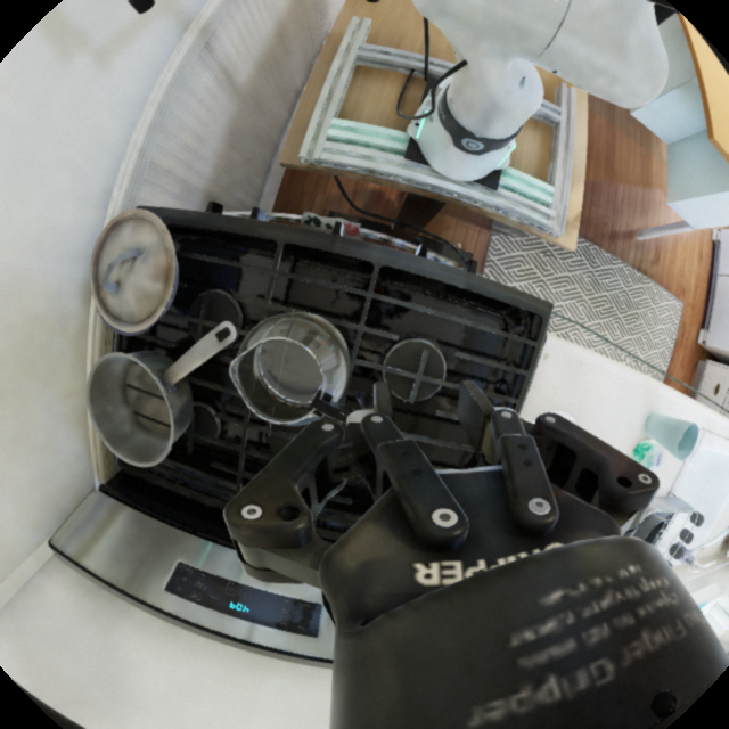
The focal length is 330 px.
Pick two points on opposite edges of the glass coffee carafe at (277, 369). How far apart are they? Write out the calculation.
True size: about 14.6 cm
Edges: (229, 372), (349, 366)
Size in the image = sqrt((349 - 229)^2 + (372 - 366)^2) = 120 px
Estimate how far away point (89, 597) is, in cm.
34.0
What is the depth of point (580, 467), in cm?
9.8
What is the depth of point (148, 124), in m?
0.412
